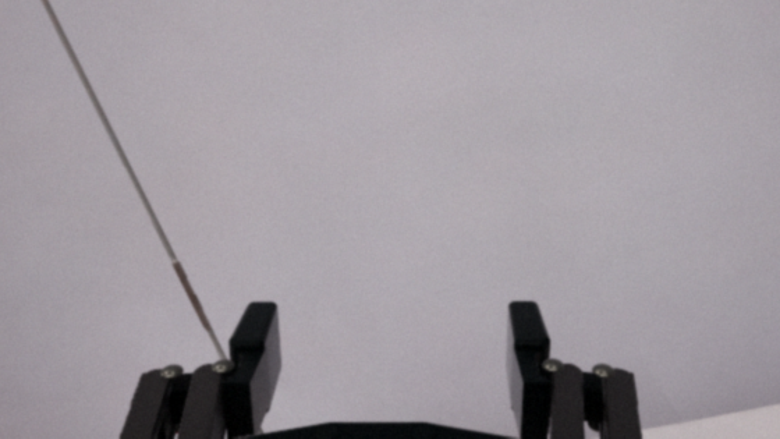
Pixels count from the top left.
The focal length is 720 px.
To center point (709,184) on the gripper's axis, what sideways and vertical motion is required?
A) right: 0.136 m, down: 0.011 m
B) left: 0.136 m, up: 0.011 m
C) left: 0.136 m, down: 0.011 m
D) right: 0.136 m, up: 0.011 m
A
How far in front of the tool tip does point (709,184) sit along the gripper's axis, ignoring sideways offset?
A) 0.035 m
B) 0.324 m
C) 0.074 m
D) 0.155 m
D
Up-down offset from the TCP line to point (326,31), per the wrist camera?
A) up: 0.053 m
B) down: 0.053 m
A
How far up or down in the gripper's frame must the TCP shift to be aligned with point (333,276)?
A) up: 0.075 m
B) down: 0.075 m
B
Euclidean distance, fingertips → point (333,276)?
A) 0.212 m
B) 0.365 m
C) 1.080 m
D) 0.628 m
A
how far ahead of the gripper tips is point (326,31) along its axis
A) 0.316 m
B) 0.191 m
B
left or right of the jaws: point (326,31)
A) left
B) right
A
